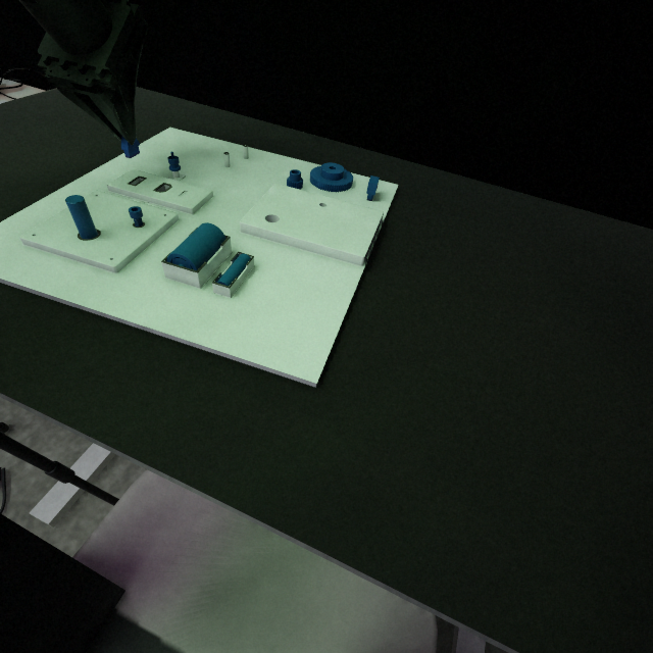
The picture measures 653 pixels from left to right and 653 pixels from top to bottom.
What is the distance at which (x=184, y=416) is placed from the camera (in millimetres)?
286

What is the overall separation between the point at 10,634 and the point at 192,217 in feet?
1.664

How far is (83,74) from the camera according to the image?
0.360 meters

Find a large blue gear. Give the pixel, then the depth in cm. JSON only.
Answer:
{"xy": [331, 173], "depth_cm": 52.7}

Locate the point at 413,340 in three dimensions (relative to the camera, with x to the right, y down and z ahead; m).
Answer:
(0.084, 0.013, 0.365)

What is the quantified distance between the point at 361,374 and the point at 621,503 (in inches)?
8.32

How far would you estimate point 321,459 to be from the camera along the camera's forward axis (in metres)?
0.275

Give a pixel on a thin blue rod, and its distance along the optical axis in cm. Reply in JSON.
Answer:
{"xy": [242, 261], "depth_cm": 38.5}

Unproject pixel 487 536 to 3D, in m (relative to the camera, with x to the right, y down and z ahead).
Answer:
(0.107, 0.139, 0.252)

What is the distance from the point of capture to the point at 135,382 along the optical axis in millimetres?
301

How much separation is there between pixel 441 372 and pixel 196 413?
0.690ft

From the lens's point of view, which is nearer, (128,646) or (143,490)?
(128,646)

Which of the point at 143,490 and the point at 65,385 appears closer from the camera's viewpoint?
the point at 65,385

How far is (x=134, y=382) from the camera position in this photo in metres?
0.301

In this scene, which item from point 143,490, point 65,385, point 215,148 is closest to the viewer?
point 65,385

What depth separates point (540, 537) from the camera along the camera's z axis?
0.837 feet

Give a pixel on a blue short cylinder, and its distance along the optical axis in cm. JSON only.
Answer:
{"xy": [79, 213], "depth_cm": 37.0}

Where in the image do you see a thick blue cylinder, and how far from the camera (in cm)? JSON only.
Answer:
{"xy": [205, 236], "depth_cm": 37.8}

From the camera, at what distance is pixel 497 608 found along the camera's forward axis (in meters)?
0.225

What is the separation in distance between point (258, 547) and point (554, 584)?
2.017 ft

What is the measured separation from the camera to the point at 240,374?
0.317 metres
